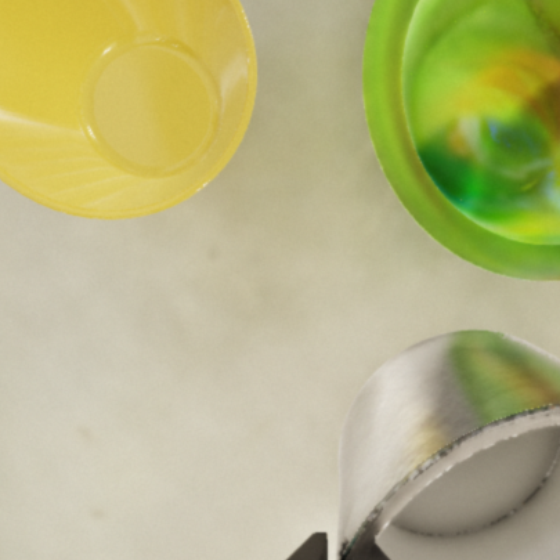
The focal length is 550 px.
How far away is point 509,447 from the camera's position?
14.8 cm

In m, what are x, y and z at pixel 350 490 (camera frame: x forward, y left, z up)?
(0.111, -0.015, -0.044)

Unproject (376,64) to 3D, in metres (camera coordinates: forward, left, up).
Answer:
(0.179, -0.033, 0.071)

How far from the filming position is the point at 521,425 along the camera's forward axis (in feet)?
0.281

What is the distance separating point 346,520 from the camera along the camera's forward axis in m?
0.105

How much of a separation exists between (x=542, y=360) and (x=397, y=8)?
0.125 m

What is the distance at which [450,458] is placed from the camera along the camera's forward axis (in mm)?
87

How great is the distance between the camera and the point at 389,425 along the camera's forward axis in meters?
0.111

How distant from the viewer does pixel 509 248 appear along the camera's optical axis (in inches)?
7.36

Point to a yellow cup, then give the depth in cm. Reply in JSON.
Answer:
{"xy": [20, 2], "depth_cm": 18.9}

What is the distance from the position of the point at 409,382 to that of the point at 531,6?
0.194m

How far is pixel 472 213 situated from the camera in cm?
23.4

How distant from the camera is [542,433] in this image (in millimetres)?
147
